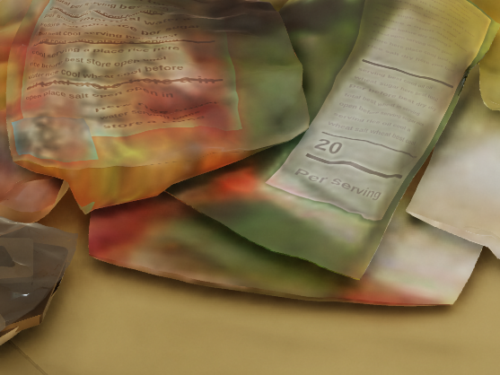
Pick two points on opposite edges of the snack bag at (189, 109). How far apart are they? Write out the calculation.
Physical size ≈ 14.0 cm
Endpoints: (7, 68), (300, 134)
Apparent size = √((300 − 7)² + (134 − 68)²) = 300 px
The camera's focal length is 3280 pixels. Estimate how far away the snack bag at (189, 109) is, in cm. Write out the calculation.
Distance = focal length × physical size / apparent size = 3280 × 14.0 / 300 = 153.1 cm
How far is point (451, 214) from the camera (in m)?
1.527
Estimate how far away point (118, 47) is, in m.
1.530
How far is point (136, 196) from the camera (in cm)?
151.6
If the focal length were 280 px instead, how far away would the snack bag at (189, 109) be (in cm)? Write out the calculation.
Distance = focal length × physical size / apparent size = 280 × 14.0 / 300 = 13.1 cm
